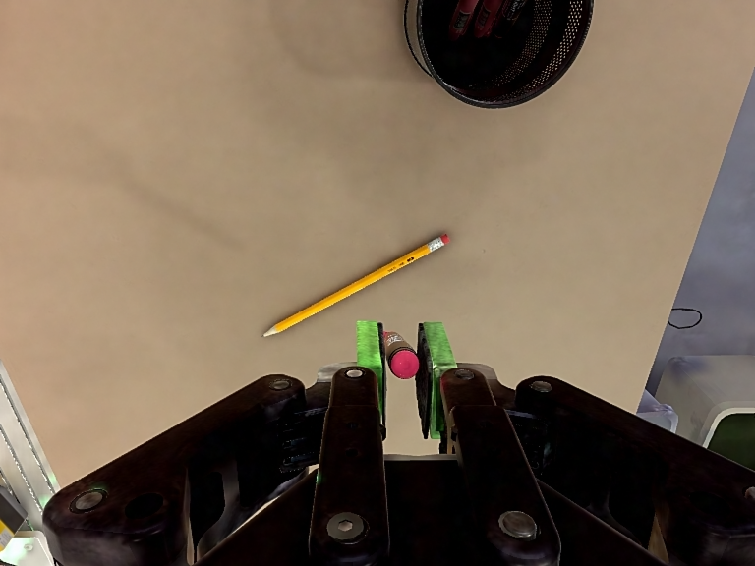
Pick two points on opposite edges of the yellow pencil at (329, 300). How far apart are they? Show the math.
True size ≈ 18.1 cm
Edge pixels: (262, 337), (448, 237)
Size in the image = √((448 - 262)² + (337 - 237)²) = 211 px
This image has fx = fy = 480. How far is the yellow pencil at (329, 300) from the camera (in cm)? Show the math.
Distance from the camera = focal length × true size / size in the image = 480 × 18.1 / 211 = 41.2 cm
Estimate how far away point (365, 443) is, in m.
0.091
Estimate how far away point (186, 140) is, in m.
0.348
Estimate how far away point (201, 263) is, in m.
0.395
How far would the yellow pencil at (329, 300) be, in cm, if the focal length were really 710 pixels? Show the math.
Distance from the camera = focal length × true size / size in the image = 710 × 18.1 / 211 = 60.9 cm
